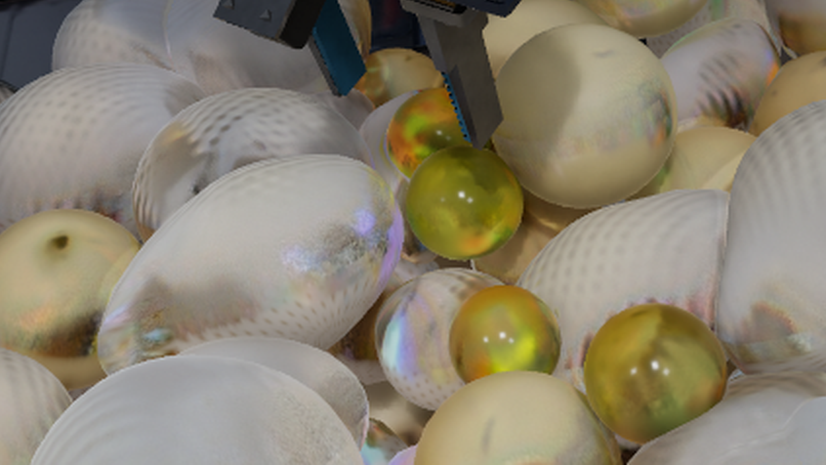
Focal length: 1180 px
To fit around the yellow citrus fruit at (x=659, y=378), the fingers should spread 5.2 centimeters.
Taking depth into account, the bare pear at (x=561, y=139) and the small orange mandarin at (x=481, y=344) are 9.5 centimeters apart.
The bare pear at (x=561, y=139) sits 49.2 centimeters from the camera.
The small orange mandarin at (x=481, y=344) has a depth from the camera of 45.3 centimeters.
